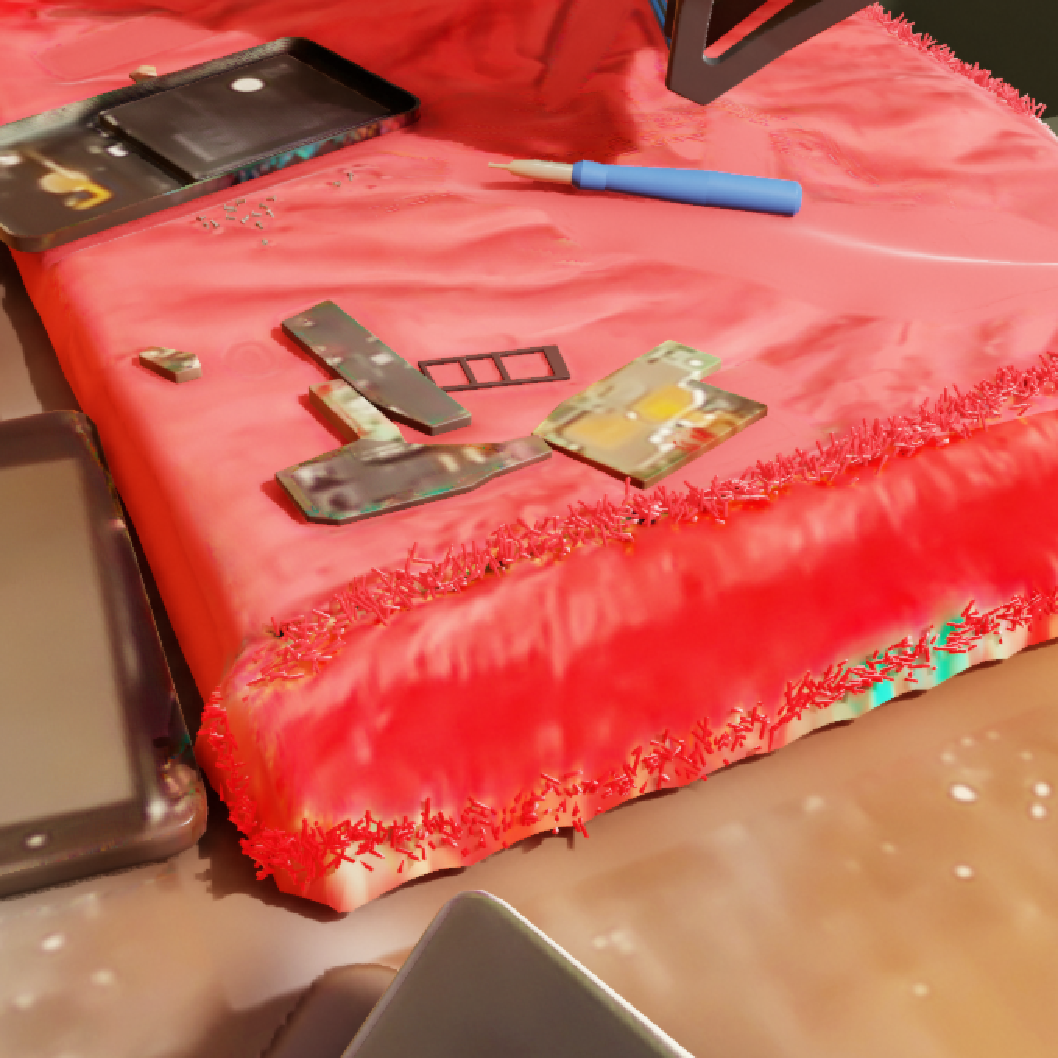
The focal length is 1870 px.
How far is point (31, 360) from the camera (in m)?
0.557
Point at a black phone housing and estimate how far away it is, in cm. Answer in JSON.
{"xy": [123, 131], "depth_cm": 63.6}
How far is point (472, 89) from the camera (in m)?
0.666
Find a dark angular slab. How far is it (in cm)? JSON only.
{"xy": [342, 499], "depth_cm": 44.5}
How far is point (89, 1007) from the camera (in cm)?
36.5
